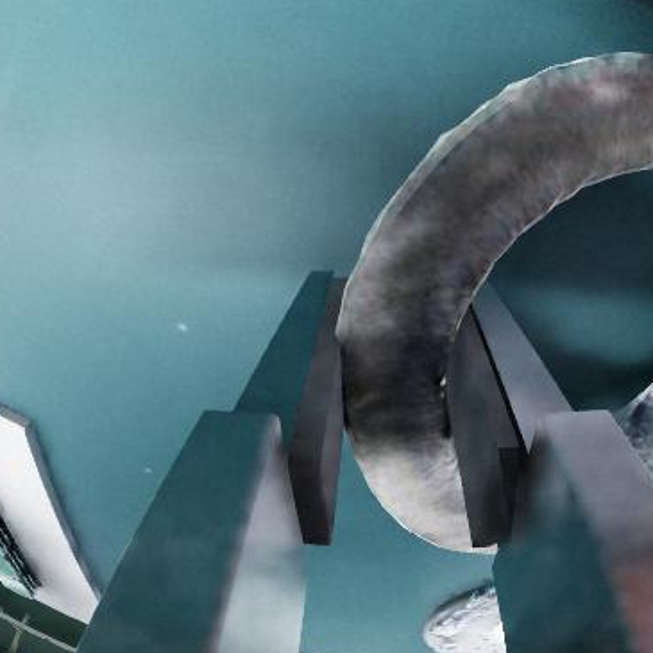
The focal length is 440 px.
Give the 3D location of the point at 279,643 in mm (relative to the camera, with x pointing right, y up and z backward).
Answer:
(-5, -26, -30)

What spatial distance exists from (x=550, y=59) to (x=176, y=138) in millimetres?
85

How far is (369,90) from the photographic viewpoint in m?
0.084

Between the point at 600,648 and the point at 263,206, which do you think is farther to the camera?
the point at 263,206

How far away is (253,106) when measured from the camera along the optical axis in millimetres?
88

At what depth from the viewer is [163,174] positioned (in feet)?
0.319

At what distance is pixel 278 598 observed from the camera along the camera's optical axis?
31 millimetres

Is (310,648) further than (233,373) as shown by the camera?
Yes

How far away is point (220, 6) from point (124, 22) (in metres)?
0.025

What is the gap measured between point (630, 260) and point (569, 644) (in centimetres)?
10.1

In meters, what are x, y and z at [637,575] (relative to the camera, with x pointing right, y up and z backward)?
(0.017, -0.015, -0.018)

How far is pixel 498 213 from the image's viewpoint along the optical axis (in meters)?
0.047

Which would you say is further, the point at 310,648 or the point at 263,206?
the point at 310,648

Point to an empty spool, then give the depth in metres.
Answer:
(437,240), 0.049 metres

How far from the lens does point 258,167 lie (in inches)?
3.71

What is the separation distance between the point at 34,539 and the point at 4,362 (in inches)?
4.77

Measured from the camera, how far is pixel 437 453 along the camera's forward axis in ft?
0.206

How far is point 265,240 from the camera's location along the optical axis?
102 mm
